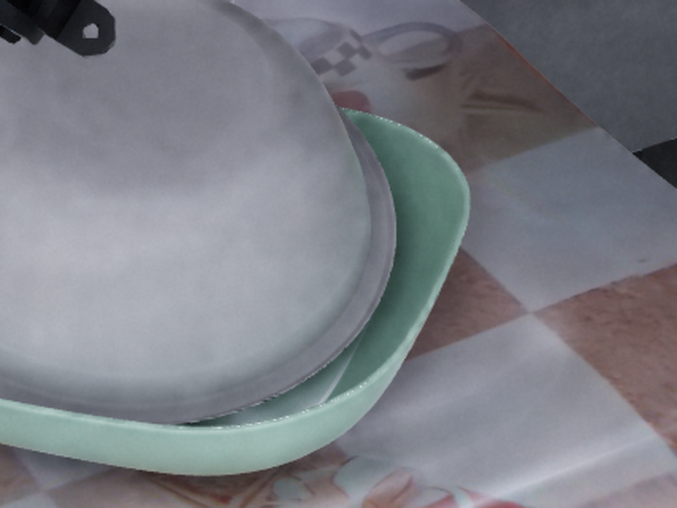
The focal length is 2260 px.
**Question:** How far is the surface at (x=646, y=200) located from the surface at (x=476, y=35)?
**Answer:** about 94 millimetres

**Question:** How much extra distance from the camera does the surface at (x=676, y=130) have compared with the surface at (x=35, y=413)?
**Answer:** about 473 millimetres

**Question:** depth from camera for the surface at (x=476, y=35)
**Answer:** about 682 millimetres

